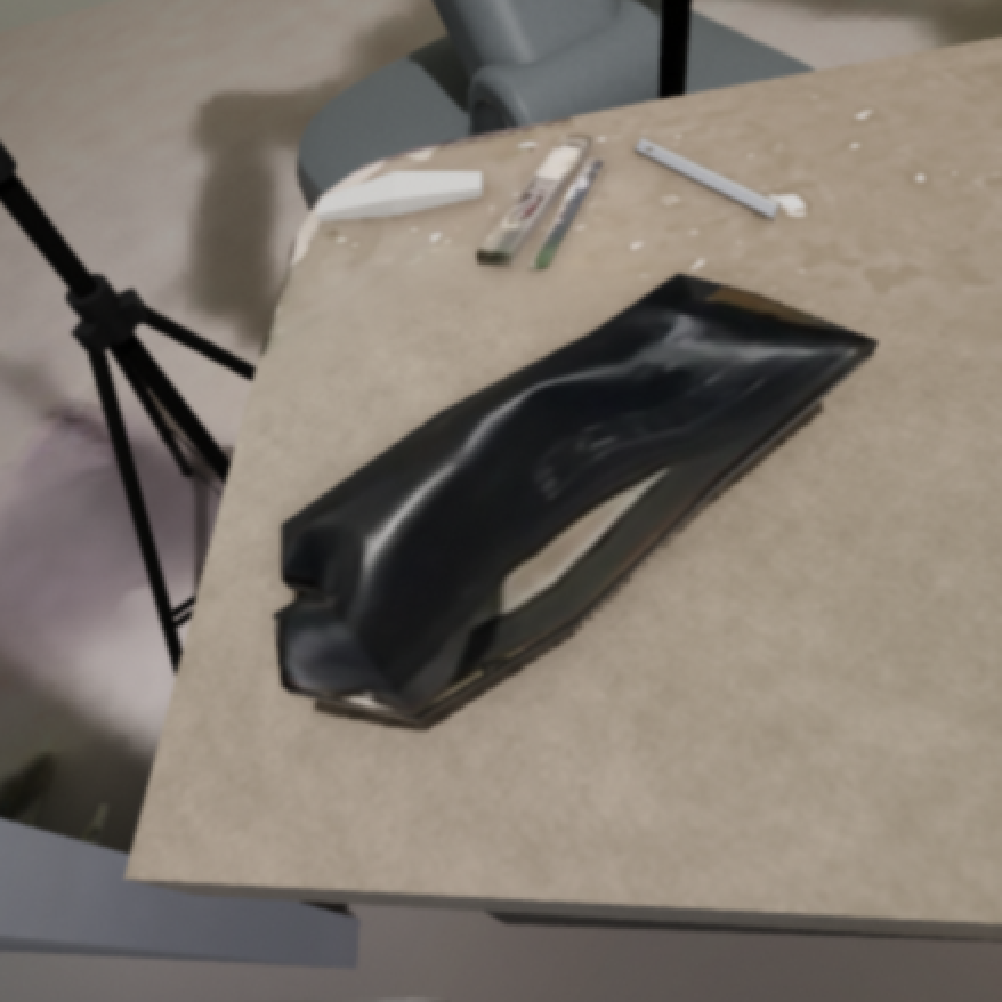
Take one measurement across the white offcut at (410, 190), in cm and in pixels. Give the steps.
Actual size ≈ 9.1 cm
Opposite edges: (317, 206), (483, 178)
Size in the image = √((483 − 317)² + (206 − 178)²) = 168 px
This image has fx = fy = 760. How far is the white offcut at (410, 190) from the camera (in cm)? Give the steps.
Depth = focal length × actual size / size in the image = 760 × 9.1 / 168 = 41.2 cm
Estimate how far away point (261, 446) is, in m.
0.332
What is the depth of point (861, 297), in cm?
30.0
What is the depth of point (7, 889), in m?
0.311
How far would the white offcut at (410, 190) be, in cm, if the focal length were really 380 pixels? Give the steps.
Depth = focal length × actual size / size in the image = 380 × 9.1 / 168 = 20.6 cm
